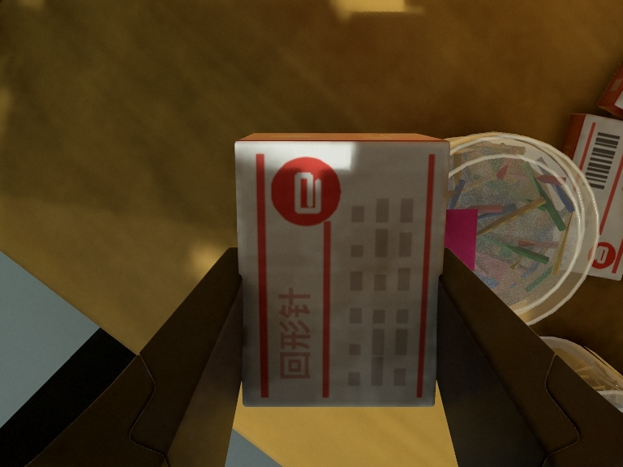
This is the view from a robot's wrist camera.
depth at the point at (x=92, y=204)	0.18 m
the point at (x=359, y=47) depth	0.17 m
farthest of the point at (x=234, y=66) and the point at (x=171, y=377)	The point at (x=234, y=66)
the point at (x=472, y=328) depth from viewpoint	0.09 m
the point at (x=582, y=410) distance to camera	0.07 m
